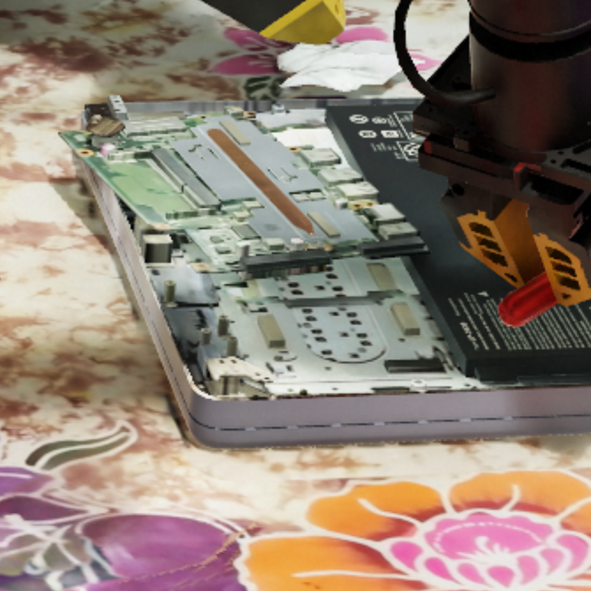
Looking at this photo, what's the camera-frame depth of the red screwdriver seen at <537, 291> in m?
Roughly 2.06m
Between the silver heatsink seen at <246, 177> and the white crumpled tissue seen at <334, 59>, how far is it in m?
Roughly 0.21m
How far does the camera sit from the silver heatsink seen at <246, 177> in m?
Roughly 2.22m
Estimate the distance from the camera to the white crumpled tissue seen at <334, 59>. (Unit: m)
Roughly 2.41m
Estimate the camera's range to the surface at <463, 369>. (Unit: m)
Roughly 2.09m
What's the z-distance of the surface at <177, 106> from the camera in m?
Roughly 2.32m
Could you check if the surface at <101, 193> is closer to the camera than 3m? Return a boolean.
True
